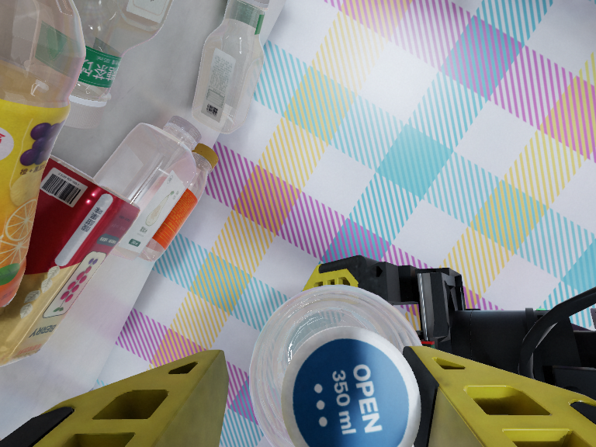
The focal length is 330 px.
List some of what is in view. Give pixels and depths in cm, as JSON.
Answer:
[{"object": "clear tea bottle", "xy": [242, 49], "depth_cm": 34.8}]

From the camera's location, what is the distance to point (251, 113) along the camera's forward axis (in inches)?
21.35

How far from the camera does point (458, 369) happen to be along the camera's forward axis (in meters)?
0.072

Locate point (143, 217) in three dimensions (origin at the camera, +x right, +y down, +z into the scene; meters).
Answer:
(-0.148, -0.006, 0.321)

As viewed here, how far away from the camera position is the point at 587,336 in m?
0.140

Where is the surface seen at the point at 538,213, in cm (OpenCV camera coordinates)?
(38.0, -1.7, 52.9)

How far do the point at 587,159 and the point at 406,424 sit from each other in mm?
621

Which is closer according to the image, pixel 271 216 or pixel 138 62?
pixel 138 62

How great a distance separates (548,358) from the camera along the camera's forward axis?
5.15 inches

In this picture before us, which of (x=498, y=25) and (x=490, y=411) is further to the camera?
(x=498, y=25)

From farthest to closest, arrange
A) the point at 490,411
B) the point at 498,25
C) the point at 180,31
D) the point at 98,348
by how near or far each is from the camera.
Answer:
1. the point at 98,348
2. the point at 498,25
3. the point at 180,31
4. the point at 490,411

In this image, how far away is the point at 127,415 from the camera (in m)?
0.070

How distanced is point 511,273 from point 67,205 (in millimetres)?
609

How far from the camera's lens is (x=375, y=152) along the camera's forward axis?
53.6 centimetres

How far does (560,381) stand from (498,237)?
48.0cm

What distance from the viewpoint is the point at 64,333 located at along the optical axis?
16.72 inches

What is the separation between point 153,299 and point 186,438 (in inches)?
24.29

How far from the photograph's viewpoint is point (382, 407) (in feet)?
0.229
